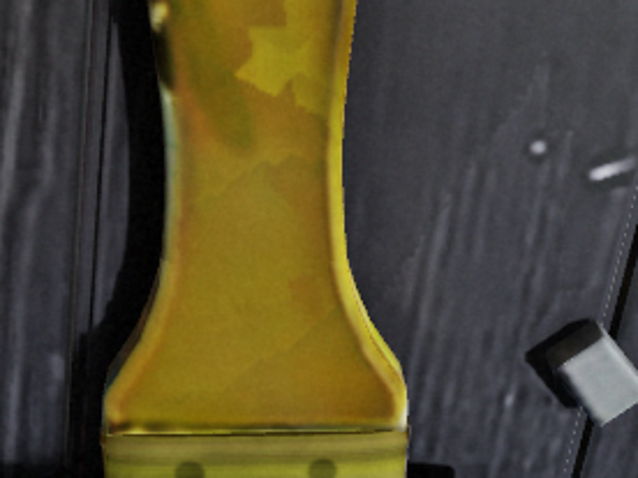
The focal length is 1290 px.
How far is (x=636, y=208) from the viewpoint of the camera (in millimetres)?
146

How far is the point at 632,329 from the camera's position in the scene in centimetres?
15.1

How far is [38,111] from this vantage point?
0.138m

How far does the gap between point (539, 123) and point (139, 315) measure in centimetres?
5.0

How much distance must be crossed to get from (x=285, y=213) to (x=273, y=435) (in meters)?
0.026

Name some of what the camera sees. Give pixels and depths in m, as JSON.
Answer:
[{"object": "small light-grey connector", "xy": [595, 359], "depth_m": 0.146}]

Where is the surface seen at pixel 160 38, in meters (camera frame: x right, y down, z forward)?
(-0.015, -0.019, 0.126)

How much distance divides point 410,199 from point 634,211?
0.026 metres

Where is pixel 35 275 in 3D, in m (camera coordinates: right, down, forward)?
(-0.032, 0.004, 0.146)

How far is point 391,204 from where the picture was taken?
14.4 cm

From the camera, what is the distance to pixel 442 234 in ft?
0.477

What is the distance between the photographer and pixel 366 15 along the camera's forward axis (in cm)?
13.5

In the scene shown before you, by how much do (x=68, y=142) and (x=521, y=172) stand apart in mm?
50

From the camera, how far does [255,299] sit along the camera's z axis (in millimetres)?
137

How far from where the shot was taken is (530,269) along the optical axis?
0.483ft
